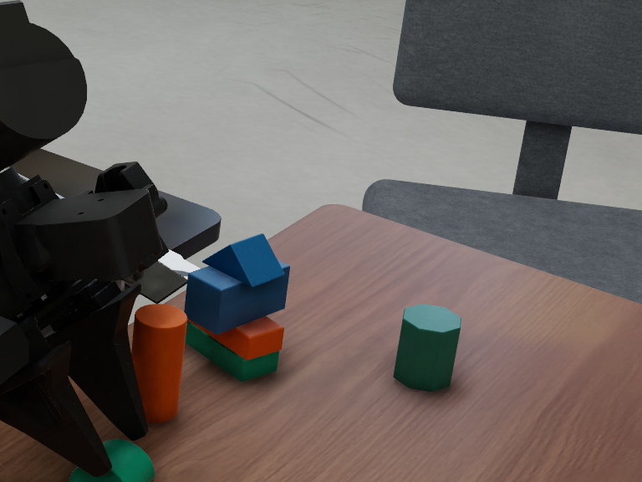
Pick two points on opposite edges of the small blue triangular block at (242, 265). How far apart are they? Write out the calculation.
Real size: about 2.7 cm
Edges: (234, 243), (250, 286)
Size in the image = sqrt((250 - 234)^2 + (286 - 243)^2) = 46 px
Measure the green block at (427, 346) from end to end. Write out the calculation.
Real size: about 5.2 cm
Edges: (420, 389), (434, 305)
Size in the image = sqrt((434 - 420)^2 + (389 - 305)^2) = 85 px
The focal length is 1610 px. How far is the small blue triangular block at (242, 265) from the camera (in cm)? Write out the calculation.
Distance from the camera = focal length * real size / size in the image = 1610 * 2.7 / 46 = 94.5 cm
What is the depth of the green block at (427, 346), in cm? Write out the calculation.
Distance from the camera = focal length * real size / size in the image = 1610 * 5.2 / 85 = 98.5 cm
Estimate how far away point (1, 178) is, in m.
0.792
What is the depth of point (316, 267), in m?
1.108
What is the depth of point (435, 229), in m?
1.971
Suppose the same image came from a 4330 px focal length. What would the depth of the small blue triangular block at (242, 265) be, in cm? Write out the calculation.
Distance from the camera = focal length * real size / size in the image = 4330 * 2.7 / 46 = 254.2 cm
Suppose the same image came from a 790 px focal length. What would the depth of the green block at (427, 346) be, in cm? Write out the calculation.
Distance from the camera = focal length * real size / size in the image = 790 * 5.2 / 85 = 48.3 cm
